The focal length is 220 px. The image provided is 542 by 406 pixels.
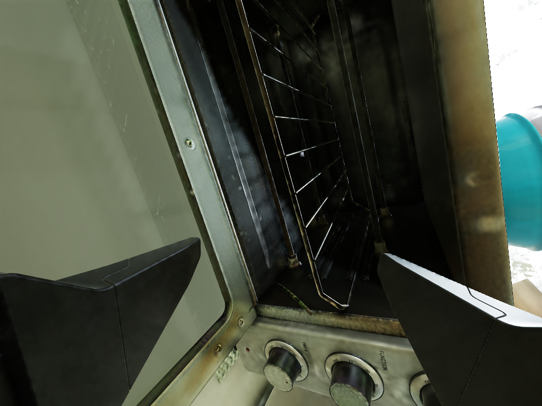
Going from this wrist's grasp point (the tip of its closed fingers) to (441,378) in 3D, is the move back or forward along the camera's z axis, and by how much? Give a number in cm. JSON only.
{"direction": "back", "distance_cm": 4.0}

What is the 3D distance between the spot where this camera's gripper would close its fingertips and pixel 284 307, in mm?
123

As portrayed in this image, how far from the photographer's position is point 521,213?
159 millimetres

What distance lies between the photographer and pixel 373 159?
1.093 feet

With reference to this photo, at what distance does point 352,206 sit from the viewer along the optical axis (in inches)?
16.69

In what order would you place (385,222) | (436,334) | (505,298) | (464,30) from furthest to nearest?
(385,222) > (505,298) > (464,30) > (436,334)

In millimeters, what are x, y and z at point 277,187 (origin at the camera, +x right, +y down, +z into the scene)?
(8, -21, 301)

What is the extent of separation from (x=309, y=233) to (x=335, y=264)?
0.343ft

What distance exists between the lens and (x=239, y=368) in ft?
0.94

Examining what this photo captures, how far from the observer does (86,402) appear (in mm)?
53

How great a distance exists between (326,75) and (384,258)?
37.7cm

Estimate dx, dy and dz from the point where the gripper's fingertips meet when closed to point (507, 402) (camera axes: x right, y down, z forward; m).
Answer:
(0.046, 0.021, -0.057)

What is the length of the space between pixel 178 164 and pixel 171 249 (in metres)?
0.11

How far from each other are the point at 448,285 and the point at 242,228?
0.556 ft

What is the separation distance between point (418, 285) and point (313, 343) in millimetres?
140

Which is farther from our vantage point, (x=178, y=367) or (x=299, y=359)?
(x=299, y=359)

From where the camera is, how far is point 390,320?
0.532 ft

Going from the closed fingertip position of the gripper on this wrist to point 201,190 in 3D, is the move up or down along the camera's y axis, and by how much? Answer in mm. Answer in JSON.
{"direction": "up", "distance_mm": 36}

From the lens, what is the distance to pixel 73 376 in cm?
4.9

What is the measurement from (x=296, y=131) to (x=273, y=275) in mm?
246

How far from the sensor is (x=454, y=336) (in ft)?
0.22

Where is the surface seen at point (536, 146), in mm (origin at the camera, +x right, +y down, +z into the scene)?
(179, -38, 151)

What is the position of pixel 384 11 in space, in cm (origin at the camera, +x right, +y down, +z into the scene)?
(16.2, -27.4, 32.1)

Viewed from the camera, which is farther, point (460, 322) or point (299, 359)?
point (299, 359)

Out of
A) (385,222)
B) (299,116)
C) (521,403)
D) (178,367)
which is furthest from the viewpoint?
(299,116)

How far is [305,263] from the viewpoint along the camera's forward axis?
27.8cm

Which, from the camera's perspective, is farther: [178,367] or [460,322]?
[178,367]
